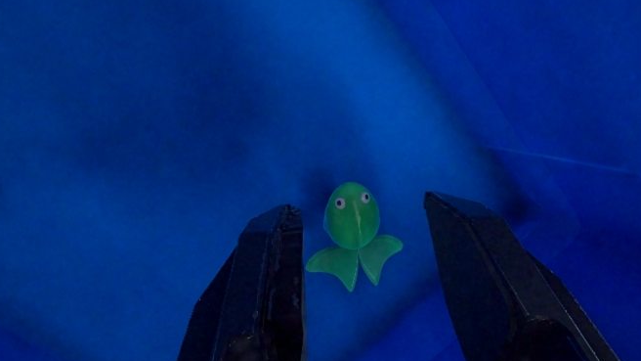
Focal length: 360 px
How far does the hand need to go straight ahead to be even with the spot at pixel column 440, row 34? ~2.4cm.
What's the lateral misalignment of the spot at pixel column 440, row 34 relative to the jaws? Right: 2.5cm.
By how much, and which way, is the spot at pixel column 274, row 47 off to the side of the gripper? Left: 2.5cm.
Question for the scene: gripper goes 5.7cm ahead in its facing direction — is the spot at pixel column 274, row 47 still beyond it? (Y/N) N.
